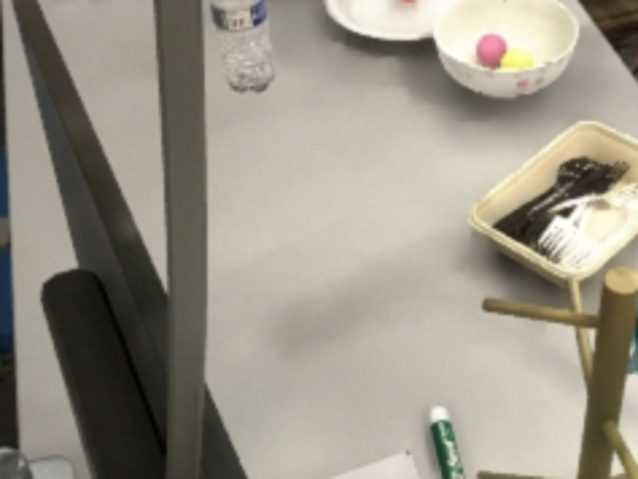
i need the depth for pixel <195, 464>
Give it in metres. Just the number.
0.20
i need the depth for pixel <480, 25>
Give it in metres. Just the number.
1.44
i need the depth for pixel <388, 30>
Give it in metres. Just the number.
1.50
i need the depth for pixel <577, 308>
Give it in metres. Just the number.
0.79
